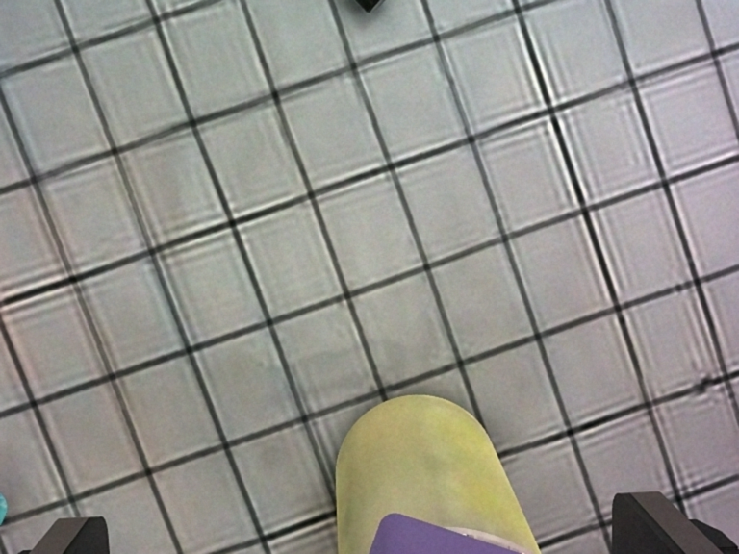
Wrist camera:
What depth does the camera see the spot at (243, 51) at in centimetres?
36.6 centimeters.
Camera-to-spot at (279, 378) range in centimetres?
38.1 centimeters.
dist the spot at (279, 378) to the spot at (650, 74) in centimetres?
21.6 centimeters.
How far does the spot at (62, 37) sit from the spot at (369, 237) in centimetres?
16.0 centimeters.
